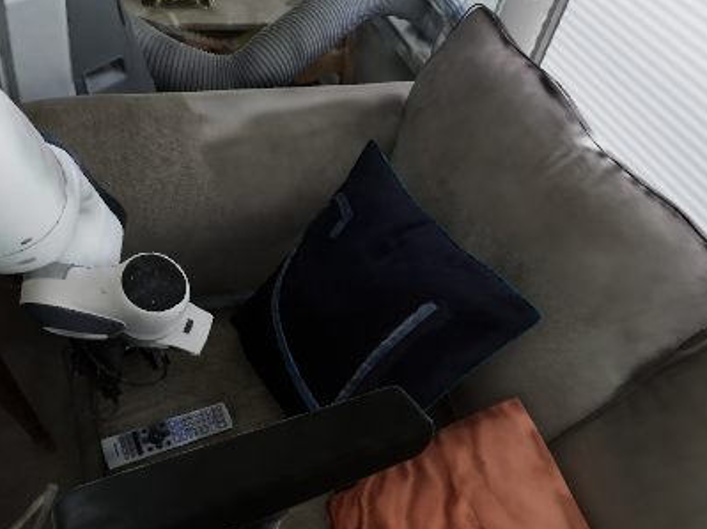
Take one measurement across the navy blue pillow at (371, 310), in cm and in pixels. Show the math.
Real span ≈ 37.1 cm
Endpoints: (276, 403), (448, 237)
Span in the image = √((448 − 276)² + (403 − 237)²) = 239 px
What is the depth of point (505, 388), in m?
0.82
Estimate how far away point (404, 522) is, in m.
0.73
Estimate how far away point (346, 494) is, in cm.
81.5
